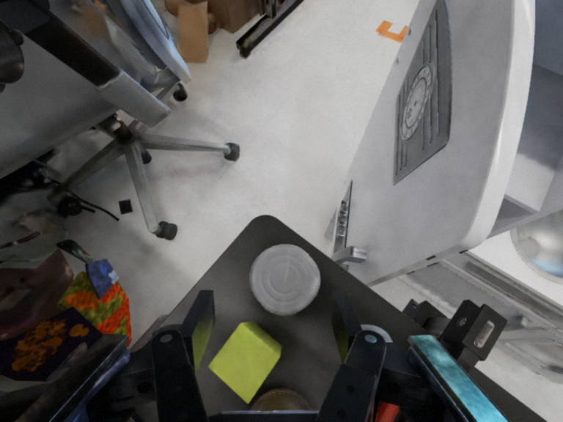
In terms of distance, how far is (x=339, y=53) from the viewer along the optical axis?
1.31 metres

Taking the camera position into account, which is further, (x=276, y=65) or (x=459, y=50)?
(x=276, y=65)

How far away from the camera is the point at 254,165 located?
1.10 metres

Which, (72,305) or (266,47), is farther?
(266,47)

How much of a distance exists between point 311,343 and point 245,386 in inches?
2.99

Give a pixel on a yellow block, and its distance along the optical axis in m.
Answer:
(243,372), 0.157 m

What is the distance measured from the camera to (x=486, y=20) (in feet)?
0.45

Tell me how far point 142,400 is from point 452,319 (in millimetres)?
200

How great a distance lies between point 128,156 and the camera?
0.94 meters

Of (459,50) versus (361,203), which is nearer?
(459,50)

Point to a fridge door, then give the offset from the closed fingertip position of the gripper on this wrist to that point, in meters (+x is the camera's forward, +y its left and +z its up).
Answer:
(432, 188), offset (0.005, -0.096, 0.065)

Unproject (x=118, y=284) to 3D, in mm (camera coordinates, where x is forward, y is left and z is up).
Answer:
(749, 440, -199)

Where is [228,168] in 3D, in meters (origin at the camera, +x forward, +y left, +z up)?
(1.095, 0.210, 0.169)

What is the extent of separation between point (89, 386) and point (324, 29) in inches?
63.94

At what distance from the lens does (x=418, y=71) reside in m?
0.22

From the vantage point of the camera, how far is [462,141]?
14.2 cm

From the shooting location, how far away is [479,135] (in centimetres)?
12.8

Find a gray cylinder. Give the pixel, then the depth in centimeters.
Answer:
[288, 285], 17.2 centimeters

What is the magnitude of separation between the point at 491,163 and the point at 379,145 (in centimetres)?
21.6

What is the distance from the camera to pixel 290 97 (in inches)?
48.07
